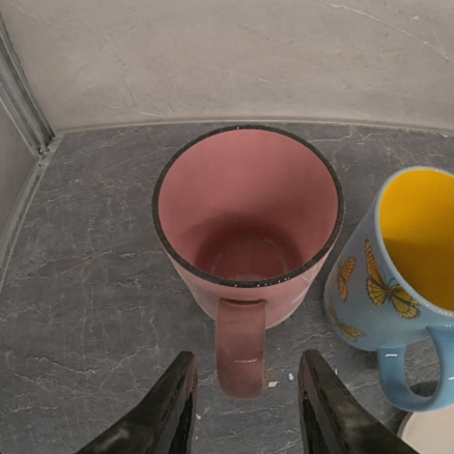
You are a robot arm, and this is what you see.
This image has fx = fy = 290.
**Determine the lateral and vertical displacement of the end effector required to align it with the blue mug near column 434, row 224 in the gripper's own frame. I need it in mm.**
127mm right and 7mm up

**How big is the sideways gap from the hand to the pink mug near column 221, row 235, and which way in mm?**
21mm left

**Is the target, the surface at column 120, row 244, left or right of where the fingers are?**
Left

**Would the hand remain short of the blue mug near column 434, row 224 following a 200mm forward move along its axis?**
No

**depth of the pink mug near column 221, row 235
I need it in mm.**
Approx. 227mm

**What advance is still needed to bring the fingertips level with the surface at column 120, row 244 in mm?**
Approx. 151mm

